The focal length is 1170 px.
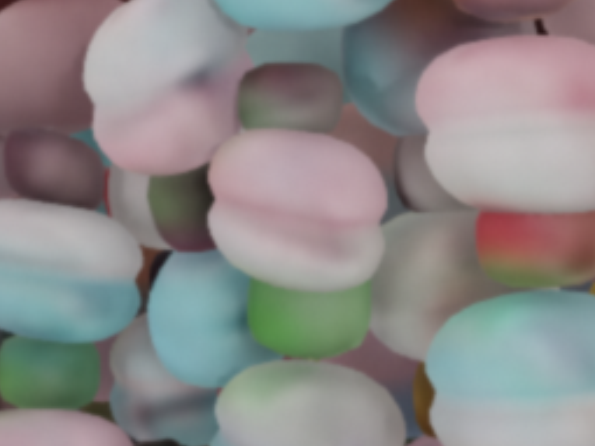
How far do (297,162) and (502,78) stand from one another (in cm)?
3.0

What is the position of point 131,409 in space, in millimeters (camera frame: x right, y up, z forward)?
(-29, -33, 208)

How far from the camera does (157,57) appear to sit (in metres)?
0.166

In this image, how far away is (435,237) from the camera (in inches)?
6.77

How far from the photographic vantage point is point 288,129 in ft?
0.548

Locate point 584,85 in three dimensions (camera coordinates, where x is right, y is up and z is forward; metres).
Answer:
(0.036, 0.017, 0.145)

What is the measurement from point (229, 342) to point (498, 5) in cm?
6.5

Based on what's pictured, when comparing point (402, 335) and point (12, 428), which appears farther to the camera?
point (12, 428)

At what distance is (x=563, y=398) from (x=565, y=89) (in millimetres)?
38

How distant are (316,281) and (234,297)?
0.021m

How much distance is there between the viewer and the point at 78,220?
0.648ft

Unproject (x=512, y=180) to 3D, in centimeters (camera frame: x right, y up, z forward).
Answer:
(2.7, 0.5, 14.6)

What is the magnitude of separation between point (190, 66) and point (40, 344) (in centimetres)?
6.1

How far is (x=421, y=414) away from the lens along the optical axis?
181mm

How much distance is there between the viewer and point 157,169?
175 mm

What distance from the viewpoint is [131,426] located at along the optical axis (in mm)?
209

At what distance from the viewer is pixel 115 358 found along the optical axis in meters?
0.212

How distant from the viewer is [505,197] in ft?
0.486
